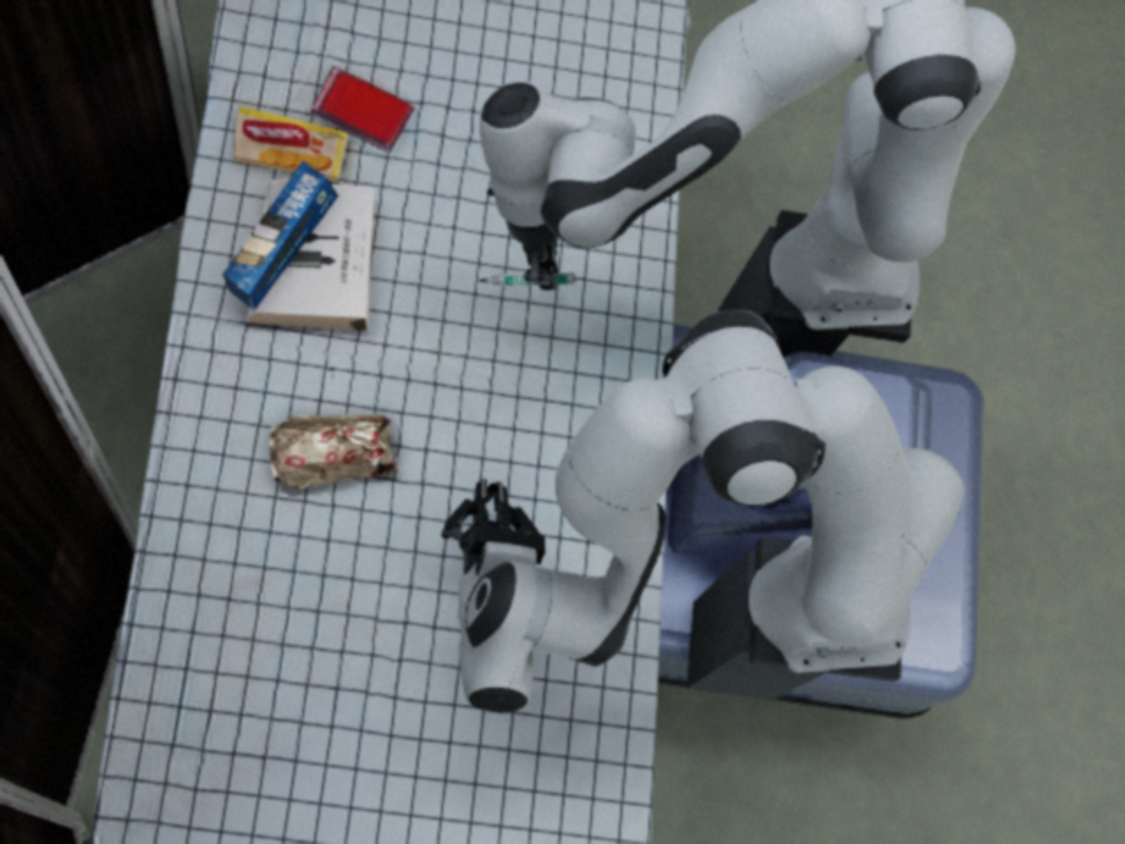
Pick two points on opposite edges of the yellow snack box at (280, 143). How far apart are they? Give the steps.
Real size ≈ 15.4 cm
Edges: (235, 133), (342, 157)
Size in the image = √((342 - 235)² + (157 - 133)²) = 110 px
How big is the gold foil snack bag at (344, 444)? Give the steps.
Real size ≈ 16.1 cm
Edges: (269, 455), (390, 438)
Size in the image = √((390 - 269)² + (455 - 438)²) = 122 px
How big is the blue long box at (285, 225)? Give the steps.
Real size ≈ 20.8 cm
Edges: (235, 295), (323, 174)
Size in the image = √((323 - 235)² + (295 - 174)²) = 150 px
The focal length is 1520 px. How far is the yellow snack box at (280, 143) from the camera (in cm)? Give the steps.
Distance from the camera = focal length · real size / size in the image = 1520 · 15.4 / 110 = 212.8 cm
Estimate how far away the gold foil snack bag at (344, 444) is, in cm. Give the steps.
Distance from the camera = focal length · real size / size in the image = 1520 · 16.1 / 122 = 200.6 cm
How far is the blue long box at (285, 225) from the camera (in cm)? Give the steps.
Distance from the camera = focal length · real size / size in the image = 1520 · 20.8 / 150 = 210.8 cm
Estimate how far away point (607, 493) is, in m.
1.539
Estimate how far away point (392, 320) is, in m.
2.130
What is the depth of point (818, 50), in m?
1.546
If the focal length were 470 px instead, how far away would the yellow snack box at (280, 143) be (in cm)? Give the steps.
Distance from the camera = focal length · real size / size in the image = 470 · 15.4 / 110 = 65.8 cm
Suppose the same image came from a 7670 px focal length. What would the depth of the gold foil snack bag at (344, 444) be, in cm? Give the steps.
Distance from the camera = focal length · real size / size in the image = 7670 · 16.1 / 122 = 1012.2 cm
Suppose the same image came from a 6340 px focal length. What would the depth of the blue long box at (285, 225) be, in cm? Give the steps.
Distance from the camera = focal length · real size / size in the image = 6340 · 20.8 / 150 = 879.1 cm
